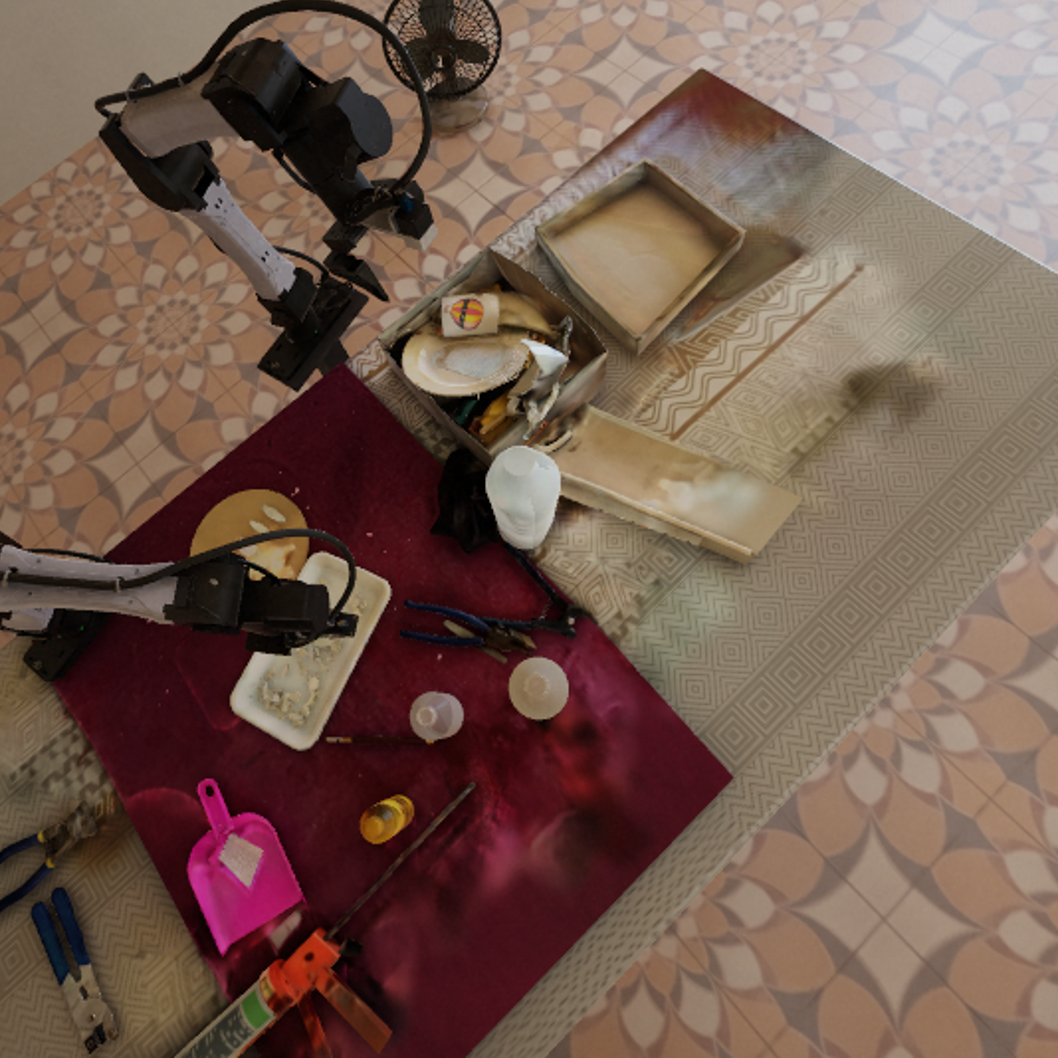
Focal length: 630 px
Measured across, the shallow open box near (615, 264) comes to 283 millimetres.
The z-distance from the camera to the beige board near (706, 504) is 903 millimetres.
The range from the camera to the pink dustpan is 867 millimetres.
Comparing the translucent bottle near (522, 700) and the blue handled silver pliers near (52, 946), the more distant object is the blue handled silver pliers.
